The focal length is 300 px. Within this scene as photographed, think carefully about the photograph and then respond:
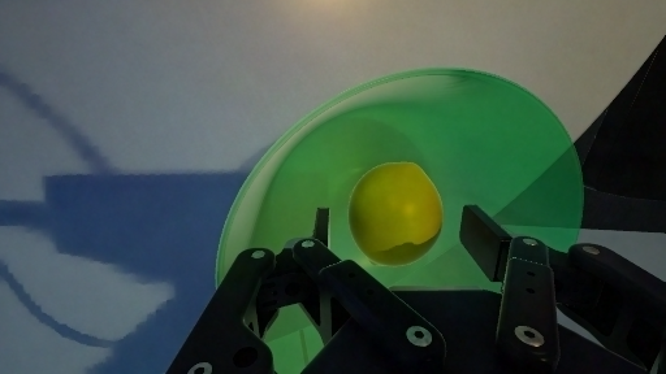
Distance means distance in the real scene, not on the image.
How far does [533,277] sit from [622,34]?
21.8 centimetres

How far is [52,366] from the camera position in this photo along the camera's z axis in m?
0.188

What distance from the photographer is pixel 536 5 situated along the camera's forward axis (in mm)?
180

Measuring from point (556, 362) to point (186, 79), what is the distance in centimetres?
17.6

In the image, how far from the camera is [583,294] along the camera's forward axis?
108mm

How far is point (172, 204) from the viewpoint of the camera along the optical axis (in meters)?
0.171

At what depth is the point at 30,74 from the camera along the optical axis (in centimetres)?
13.6

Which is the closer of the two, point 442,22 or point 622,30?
point 442,22

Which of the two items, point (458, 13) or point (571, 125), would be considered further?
point (571, 125)

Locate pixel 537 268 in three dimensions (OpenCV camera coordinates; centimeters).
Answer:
(6.4, 2.5, 9.3)

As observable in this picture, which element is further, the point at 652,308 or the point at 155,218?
the point at 155,218

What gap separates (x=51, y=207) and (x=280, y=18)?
0.508 ft

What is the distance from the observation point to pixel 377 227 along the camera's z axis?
15.1 cm

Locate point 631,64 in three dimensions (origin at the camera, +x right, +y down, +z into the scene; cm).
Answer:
(21.1, -8.7, 21.1)

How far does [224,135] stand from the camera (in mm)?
164

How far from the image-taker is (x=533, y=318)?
0.073 metres

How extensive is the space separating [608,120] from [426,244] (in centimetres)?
33.4
